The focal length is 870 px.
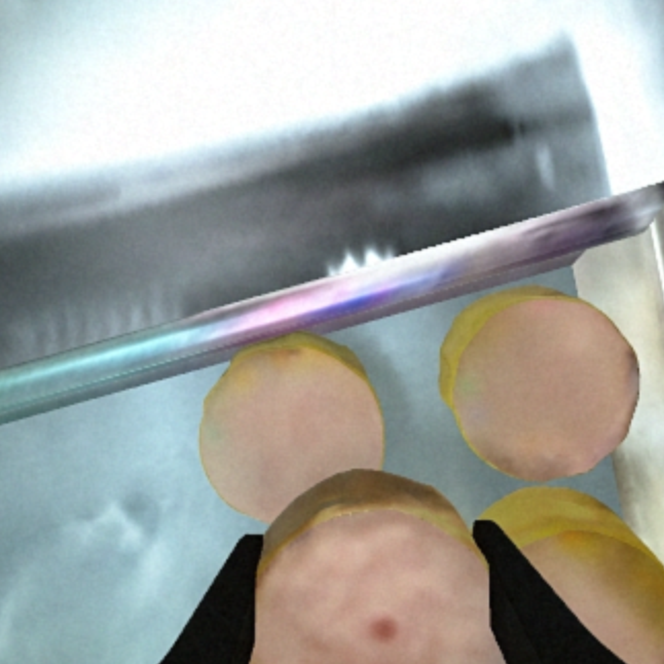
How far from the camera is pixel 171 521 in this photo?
0.203 m

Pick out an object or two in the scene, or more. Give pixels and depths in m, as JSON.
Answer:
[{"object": "dumpling", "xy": [512, 391], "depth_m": 0.165}]

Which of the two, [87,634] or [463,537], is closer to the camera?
[463,537]

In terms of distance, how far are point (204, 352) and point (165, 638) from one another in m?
0.078

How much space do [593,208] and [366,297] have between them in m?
0.046

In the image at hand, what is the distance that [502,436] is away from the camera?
16.7 cm

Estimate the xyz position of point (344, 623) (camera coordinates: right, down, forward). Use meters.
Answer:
(0.002, 0.039, 0.119)

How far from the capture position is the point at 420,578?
118mm

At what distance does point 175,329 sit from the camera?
168 mm

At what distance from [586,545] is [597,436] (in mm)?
21

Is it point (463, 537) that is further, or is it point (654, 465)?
point (654, 465)

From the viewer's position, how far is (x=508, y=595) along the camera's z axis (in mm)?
108

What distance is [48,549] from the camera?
0.669 ft

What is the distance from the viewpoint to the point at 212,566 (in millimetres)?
204

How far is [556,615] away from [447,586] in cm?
1.8

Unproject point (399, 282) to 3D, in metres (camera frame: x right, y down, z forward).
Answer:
(0.013, -0.009, 0.166)

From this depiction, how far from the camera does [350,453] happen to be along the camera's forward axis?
16.8 cm

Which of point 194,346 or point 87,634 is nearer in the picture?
point 194,346
